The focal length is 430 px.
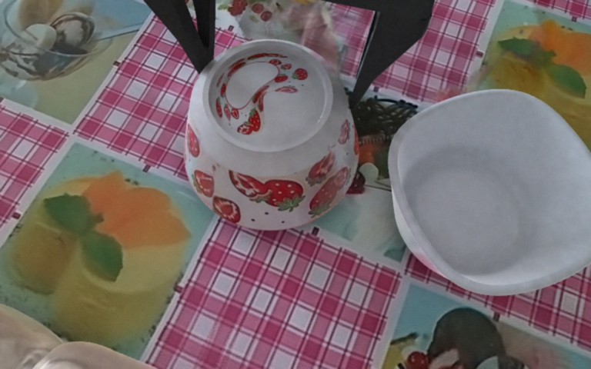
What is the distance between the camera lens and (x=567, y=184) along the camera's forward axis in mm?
249

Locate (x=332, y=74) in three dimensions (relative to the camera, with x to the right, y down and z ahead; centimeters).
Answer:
(2.0, -6.1, 23.8)

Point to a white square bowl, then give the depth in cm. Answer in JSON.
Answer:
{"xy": [473, 218], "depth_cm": 28.0}

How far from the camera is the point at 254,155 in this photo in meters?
0.217

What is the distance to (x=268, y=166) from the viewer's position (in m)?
0.217

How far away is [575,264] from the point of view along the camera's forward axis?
215mm

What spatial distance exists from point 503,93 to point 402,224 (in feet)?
0.315

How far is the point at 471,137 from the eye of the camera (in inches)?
11.01

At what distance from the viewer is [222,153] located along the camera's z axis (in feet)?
0.721

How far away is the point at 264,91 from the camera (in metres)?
0.230

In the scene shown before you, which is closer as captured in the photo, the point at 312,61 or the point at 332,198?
the point at 312,61

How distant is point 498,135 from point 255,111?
0.157m

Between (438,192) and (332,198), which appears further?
(438,192)

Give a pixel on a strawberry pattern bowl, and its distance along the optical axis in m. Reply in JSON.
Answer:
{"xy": [261, 94], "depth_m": 0.229}

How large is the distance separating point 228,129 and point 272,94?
0.100 feet

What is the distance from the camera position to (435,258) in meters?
0.215

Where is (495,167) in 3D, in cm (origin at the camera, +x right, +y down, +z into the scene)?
(13.3, -1.2, 28.7)

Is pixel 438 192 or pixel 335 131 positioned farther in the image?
pixel 438 192

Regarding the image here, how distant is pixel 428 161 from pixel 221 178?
0.459ft
